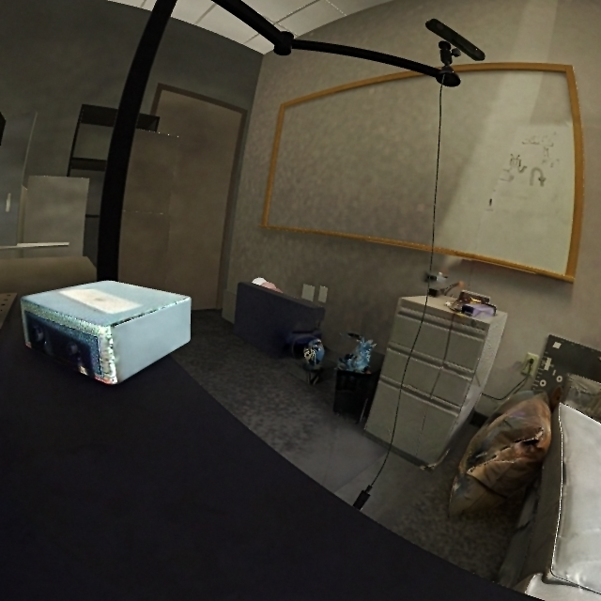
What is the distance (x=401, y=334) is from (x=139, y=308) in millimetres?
1107

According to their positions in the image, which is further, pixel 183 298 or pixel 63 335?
pixel 183 298

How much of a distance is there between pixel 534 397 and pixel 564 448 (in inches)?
18.31

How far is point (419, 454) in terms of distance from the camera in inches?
42.89

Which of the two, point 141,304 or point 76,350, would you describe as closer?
point 76,350

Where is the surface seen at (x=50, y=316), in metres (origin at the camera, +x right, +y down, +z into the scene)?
(-0.181, 0.012, 0.164)

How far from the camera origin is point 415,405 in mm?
1115

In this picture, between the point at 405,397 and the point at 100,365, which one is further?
the point at 405,397

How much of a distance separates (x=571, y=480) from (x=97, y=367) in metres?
0.934

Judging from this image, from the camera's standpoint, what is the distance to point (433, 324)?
106.5cm

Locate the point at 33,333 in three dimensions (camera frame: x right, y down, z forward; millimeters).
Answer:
(-204, 26, 164)

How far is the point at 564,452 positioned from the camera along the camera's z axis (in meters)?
0.545

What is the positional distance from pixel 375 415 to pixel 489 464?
577 mm

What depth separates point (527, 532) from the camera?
1.601ft

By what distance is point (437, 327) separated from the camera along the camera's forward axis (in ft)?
3.444

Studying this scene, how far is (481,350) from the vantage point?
924 millimetres

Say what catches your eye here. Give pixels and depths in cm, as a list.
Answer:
- filing cabinet drawer (453, 380): 100.0 cm
- large bag (506, 467): 72.2 cm

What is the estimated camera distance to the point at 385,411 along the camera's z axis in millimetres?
1221
